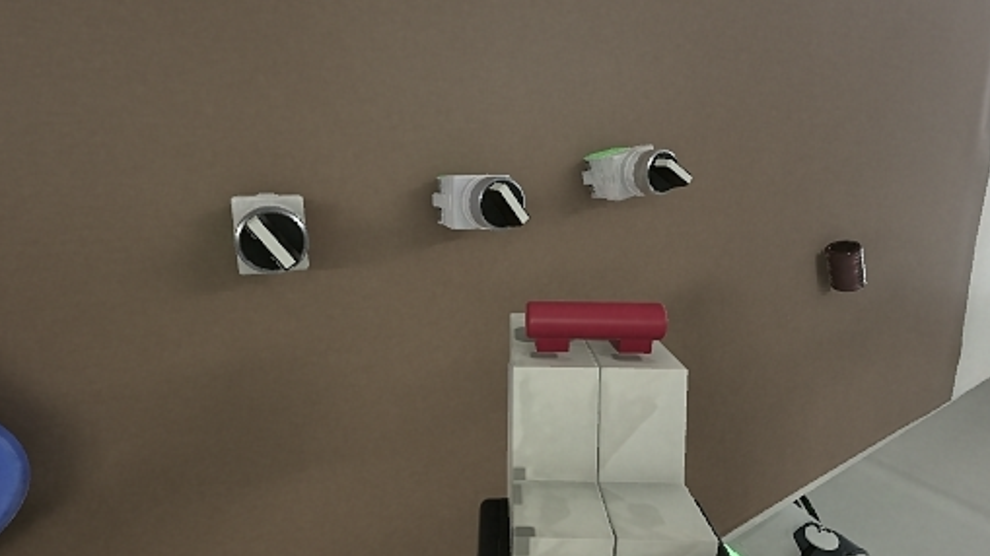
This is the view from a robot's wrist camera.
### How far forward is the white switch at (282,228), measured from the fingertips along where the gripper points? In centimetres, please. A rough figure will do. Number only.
9

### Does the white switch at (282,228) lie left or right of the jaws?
left

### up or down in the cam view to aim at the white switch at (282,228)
up

